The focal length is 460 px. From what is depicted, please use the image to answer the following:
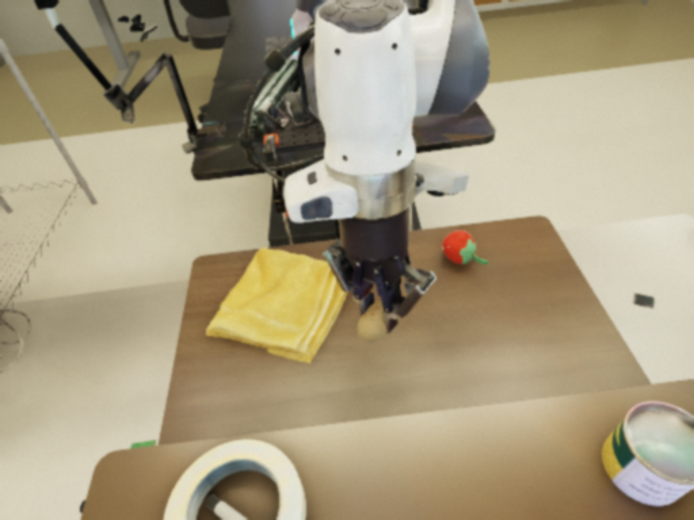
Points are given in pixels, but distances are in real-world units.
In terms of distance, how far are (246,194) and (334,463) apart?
1.81 m

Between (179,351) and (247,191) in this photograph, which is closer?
(179,351)

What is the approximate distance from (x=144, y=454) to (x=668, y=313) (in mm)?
1619

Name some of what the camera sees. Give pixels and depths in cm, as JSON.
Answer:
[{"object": "red tomato plush", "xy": [454, 248], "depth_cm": 72.5}, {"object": "white marker", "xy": [225, 511], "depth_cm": 37.8}, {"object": "beige potato", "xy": [374, 321], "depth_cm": 55.4}, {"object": "yellow towel", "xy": [269, 312], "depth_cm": 68.4}]

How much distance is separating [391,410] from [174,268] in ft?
4.69

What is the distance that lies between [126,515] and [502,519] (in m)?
0.32

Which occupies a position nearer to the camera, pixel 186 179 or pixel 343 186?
pixel 343 186

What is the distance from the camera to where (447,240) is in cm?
73.7

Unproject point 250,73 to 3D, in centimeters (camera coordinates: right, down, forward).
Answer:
(-24.9, -47.9, 118.2)

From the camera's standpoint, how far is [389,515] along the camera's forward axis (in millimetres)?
387

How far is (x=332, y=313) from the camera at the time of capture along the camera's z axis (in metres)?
0.69

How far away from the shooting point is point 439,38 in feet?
1.41

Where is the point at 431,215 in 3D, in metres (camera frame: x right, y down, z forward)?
(0.350, -0.182, 1.903)

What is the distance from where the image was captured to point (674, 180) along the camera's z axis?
194.0cm

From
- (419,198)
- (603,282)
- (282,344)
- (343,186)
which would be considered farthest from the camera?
(419,198)

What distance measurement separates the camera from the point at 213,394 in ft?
2.03

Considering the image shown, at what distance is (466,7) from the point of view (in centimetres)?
43.8

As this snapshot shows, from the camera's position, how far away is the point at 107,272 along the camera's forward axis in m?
1.82
